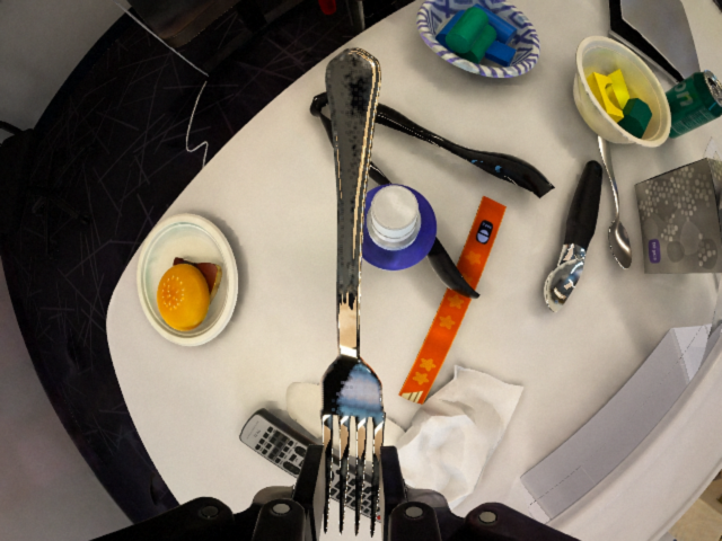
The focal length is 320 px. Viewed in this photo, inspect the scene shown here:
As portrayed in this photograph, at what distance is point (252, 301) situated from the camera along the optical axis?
1.073 feet

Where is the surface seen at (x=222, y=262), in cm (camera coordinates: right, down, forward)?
(-15.1, -0.9, 32.5)

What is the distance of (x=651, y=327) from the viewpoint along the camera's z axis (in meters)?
0.282

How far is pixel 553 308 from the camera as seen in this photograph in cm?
28.2

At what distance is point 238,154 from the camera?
33.2cm

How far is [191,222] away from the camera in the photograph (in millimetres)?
316

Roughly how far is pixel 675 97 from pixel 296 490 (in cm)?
53.9

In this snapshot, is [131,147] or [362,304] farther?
[131,147]

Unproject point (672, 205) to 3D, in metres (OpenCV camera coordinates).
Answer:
(0.343, -0.071, 0.223)

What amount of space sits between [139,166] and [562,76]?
157.6 cm

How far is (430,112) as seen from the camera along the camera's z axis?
312 millimetres

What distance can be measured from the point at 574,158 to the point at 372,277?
276mm

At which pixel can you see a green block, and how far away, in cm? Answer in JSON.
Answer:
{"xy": [465, 35], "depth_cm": 25.2}

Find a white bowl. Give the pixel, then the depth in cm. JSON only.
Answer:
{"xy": [597, 47], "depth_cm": 24.4}

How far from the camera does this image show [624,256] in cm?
27.9

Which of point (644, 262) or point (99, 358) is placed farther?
point (99, 358)

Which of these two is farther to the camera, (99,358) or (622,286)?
(99,358)

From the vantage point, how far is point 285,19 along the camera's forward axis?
111.7 centimetres

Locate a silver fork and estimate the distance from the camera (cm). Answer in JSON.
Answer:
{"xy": [351, 149], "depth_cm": 10.9}

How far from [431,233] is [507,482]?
336 mm

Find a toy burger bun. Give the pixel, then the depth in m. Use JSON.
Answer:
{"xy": [178, 311], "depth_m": 0.301}
